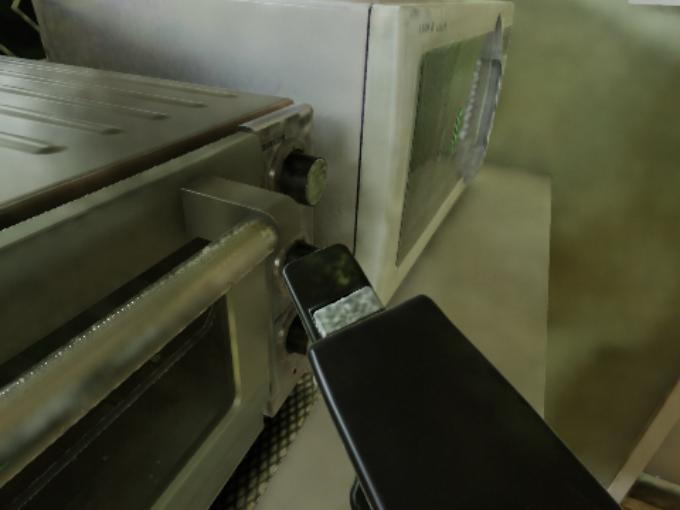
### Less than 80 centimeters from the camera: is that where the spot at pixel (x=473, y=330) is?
yes

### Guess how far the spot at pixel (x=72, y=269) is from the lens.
13.6 centimeters

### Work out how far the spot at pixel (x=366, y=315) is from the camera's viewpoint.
10.2 centimeters

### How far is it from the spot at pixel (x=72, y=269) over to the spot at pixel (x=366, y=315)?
9.5 centimeters

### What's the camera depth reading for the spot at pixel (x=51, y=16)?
44.2 centimeters

